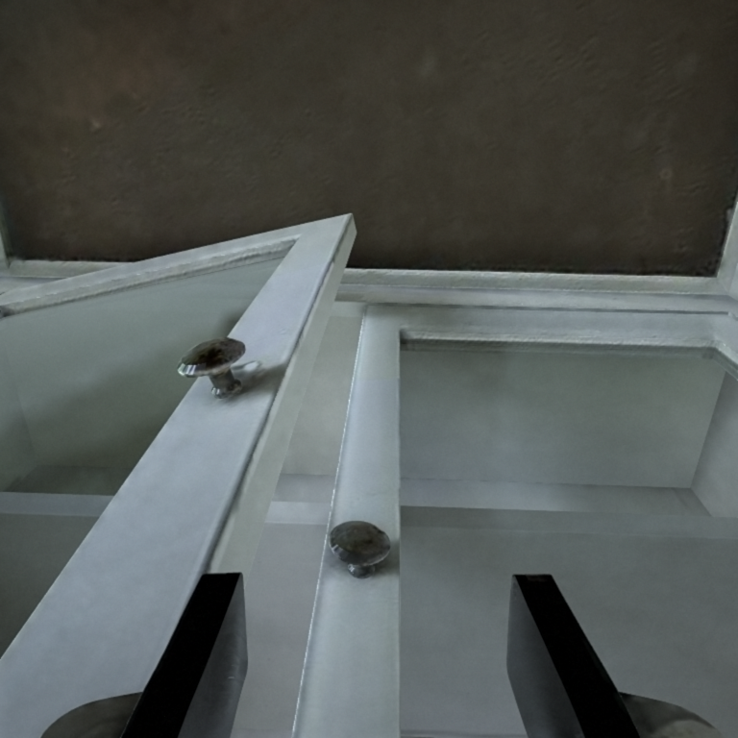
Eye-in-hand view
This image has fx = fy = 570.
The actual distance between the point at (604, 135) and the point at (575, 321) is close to 252 mm.
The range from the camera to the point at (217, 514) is 198 mm.
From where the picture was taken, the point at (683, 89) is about 727 mm away.
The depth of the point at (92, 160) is 796 mm.
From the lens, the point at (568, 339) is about 682 mm away.
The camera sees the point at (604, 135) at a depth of 754 mm.
